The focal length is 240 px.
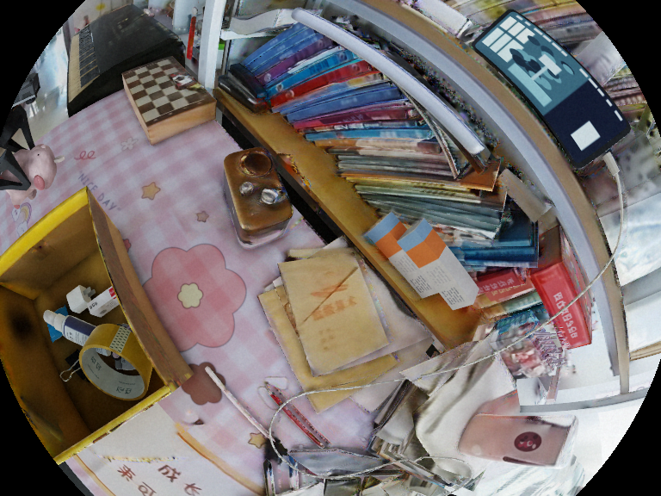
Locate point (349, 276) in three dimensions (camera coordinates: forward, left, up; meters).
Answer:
(0.356, -0.029, -0.043)

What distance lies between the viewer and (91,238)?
0.687ft

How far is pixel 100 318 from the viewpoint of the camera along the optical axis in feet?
0.669

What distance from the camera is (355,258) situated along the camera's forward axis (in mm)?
372

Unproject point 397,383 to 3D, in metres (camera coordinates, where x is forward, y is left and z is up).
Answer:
(0.328, -0.105, -0.214)

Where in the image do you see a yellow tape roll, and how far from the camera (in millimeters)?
[117,387], 168 millimeters

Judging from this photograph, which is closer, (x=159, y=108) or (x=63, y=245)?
(x=63, y=245)

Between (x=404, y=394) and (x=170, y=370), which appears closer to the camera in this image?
(x=170, y=370)

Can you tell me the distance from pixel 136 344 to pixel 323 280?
0.257 metres

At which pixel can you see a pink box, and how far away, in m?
(509, 446), 0.161 m

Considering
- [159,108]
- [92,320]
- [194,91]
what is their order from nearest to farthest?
1. [92,320]
2. [159,108]
3. [194,91]

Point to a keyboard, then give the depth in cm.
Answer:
(157,38), 35.2 cm

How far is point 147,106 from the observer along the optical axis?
0.299 meters

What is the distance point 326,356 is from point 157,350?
20.6 centimetres

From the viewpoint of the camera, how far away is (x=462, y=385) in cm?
26.6

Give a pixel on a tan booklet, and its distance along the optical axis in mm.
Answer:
[349, 325], 325 mm

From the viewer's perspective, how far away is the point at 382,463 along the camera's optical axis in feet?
0.826

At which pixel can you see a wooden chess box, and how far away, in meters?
(150, 80), 0.322 meters

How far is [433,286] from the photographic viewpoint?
33.2cm

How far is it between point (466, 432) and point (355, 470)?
0.167 metres

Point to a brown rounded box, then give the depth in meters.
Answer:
[265, 195], 0.299 meters

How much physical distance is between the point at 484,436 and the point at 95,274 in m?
0.577

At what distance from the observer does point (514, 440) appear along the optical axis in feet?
0.533
